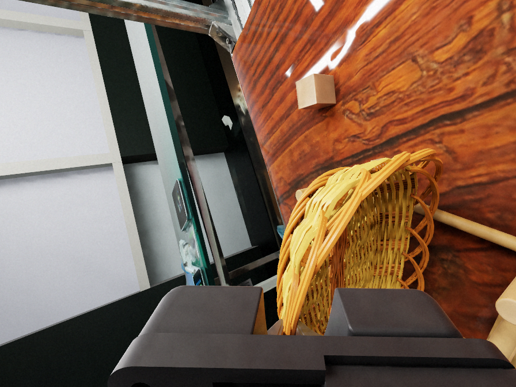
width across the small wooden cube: 1.6 inches.
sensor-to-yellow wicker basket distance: 4.0 inches.
